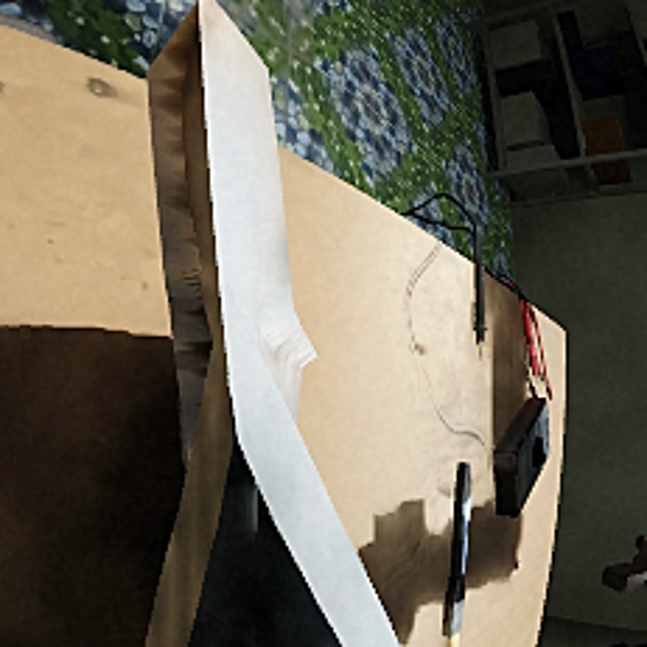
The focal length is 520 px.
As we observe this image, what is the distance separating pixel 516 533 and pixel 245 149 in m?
0.553

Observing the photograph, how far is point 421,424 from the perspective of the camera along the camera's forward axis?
1.063 feet

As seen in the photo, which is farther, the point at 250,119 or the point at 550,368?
the point at 550,368

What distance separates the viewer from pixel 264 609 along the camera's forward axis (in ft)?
0.231

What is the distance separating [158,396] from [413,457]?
0.190m

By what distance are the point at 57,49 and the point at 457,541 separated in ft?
1.266

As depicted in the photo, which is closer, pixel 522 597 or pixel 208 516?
pixel 208 516

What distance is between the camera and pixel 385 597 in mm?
284

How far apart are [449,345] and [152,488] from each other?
0.250 m

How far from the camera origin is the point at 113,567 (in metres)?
0.152

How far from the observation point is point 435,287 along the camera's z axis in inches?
13.81

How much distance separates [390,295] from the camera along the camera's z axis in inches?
11.90

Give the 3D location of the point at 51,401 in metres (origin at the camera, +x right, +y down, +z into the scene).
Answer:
(-0.083, 0.023, 0.142)

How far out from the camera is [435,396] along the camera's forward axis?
0.342 metres

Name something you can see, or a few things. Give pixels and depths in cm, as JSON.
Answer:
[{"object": "paint brush", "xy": [455, 589], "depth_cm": 35.0}]

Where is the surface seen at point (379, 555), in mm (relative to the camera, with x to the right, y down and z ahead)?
(35, 135, 280)

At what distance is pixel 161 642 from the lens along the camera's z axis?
0.036 metres

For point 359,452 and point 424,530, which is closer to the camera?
point 359,452
